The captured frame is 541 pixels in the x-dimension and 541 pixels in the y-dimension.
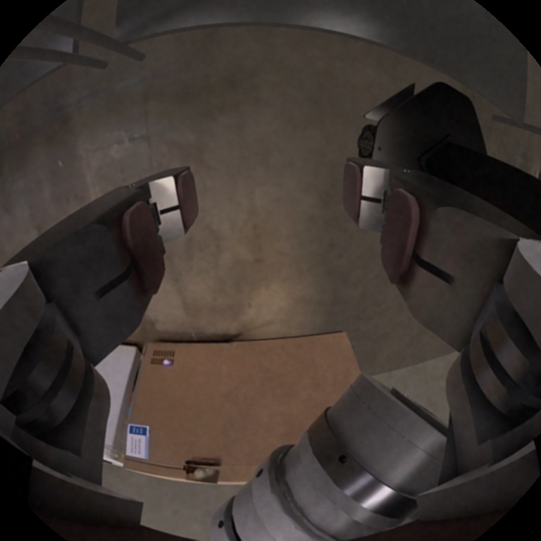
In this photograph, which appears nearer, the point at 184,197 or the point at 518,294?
the point at 518,294

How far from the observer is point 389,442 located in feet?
0.22

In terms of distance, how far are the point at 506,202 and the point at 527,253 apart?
0.57 metres

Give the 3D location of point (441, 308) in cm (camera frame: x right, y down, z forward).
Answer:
(4.7, 1.0, 5.1)

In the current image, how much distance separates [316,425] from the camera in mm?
102

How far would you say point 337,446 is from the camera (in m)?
0.08

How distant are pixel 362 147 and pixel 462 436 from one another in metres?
0.90

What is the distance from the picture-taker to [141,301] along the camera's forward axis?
0.07 meters

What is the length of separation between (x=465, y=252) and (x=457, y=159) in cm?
71.2

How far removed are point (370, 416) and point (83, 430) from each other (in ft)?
0.33

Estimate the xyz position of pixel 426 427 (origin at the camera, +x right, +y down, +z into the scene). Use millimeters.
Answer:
(61, 62, 62)

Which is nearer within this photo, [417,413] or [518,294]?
[518,294]

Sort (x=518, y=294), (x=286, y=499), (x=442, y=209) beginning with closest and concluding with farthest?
(x=518, y=294) → (x=442, y=209) → (x=286, y=499)

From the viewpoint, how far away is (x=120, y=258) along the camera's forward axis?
0.178 feet

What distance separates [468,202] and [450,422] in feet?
0.18

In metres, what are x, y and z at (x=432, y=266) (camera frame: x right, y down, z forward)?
(0.046, -0.001, 0.055)

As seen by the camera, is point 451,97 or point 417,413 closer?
point 417,413

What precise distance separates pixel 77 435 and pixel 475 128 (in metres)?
1.03

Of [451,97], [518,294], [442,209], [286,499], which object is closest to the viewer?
[518,294]

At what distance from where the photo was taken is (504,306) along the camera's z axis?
2.9 centimetres

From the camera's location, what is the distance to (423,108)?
465mm

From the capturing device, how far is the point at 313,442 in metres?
0.09

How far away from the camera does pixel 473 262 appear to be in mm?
40
